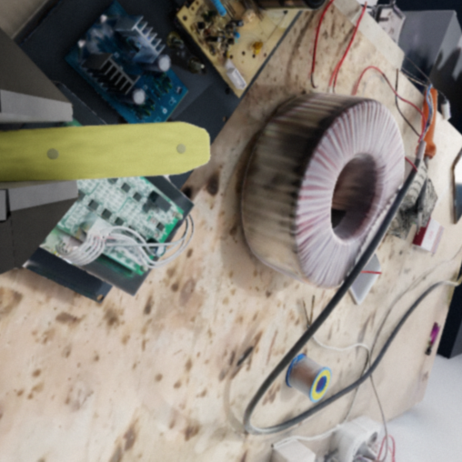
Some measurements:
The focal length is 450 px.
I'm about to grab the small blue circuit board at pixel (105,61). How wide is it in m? Around 0.053 m.
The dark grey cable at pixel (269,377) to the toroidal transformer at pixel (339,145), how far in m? Around 0.258 m.
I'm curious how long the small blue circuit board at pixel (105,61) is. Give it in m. Around 0.080 m.
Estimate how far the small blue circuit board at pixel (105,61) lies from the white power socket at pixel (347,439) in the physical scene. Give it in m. Around 0.715 m.
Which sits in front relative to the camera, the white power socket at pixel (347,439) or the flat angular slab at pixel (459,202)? The white power socket.
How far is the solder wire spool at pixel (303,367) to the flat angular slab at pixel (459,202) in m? Around 0.559 m.
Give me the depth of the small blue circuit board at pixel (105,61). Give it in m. Around 0.260 m.
